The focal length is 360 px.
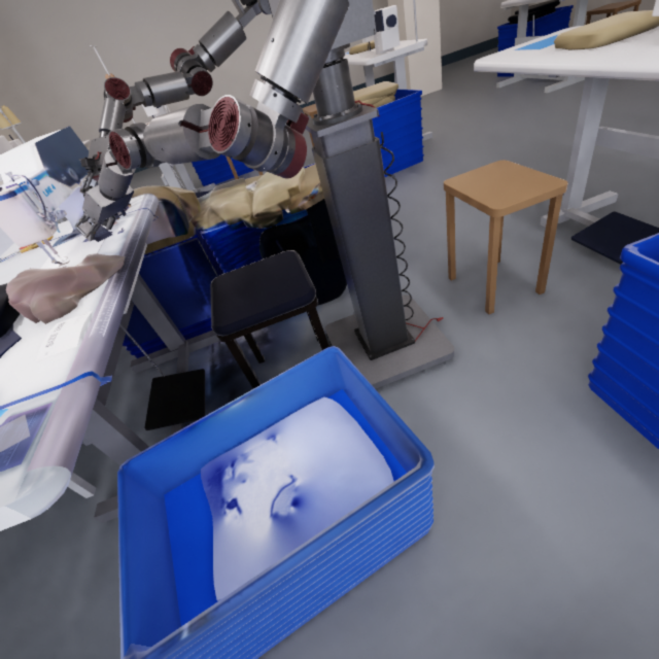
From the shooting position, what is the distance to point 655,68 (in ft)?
3.371

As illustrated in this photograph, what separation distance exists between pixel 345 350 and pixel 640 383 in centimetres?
92.4

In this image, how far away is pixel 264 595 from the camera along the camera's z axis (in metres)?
0.678

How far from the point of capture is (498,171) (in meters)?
1.379

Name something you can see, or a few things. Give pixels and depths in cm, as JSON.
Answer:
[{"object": "black stool seat", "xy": [282, 281], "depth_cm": 119.8}, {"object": "blue plastic crate", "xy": [281, 597], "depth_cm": 70.7}]

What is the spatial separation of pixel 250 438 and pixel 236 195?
1.189 m

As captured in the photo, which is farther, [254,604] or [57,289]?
[57,289]

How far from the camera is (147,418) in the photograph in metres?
1.379

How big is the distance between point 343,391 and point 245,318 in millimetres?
375

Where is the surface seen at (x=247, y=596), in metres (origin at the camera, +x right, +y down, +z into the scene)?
(-0.144, 0.470, 0.626)

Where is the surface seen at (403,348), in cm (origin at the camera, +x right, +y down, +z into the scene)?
(28.9, 7.5, 139.7)

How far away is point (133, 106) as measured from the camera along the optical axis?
1022 mm

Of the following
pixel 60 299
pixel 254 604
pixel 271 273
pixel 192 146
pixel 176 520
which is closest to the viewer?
pixel 192 146

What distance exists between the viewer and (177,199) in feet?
4.784

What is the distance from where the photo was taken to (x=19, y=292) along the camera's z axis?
0.748 meters

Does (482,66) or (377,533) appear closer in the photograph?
(377,533)

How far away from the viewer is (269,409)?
102.2 centimetres

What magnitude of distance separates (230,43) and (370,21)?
1.905 ft
